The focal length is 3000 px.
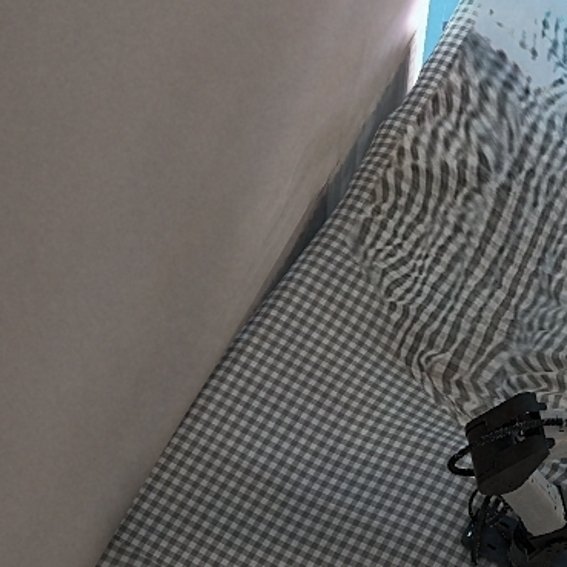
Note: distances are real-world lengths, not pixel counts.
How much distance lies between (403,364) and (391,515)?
30.8 centimetres

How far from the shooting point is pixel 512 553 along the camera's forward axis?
13.987ft

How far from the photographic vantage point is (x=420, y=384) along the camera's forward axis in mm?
4534

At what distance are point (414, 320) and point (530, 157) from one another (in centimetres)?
31.8

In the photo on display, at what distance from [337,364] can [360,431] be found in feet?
0.417

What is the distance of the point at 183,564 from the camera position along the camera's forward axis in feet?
14.229

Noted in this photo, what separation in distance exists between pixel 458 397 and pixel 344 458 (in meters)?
0.217

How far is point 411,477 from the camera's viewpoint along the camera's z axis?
4373 millimetres

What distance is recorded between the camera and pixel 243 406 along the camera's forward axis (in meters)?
4.468

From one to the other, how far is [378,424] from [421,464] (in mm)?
105

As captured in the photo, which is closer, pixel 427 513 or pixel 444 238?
pixel 427 513

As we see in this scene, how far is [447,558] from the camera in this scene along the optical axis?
429.5 cm

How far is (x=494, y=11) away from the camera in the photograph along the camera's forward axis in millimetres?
4831

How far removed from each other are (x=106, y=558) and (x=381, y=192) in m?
0.750

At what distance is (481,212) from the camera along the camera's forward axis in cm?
463.7

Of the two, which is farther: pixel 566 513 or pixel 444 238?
pixel 444 238

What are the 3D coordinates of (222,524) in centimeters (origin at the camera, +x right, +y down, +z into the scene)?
(-8.9, 35.0, 436.9)

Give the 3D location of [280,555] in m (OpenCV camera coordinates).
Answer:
(-0.004, 0.393, 4.343)

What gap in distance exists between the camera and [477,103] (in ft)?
15.529

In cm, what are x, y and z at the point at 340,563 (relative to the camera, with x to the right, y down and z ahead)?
(8.2, 40.2, 432.4)
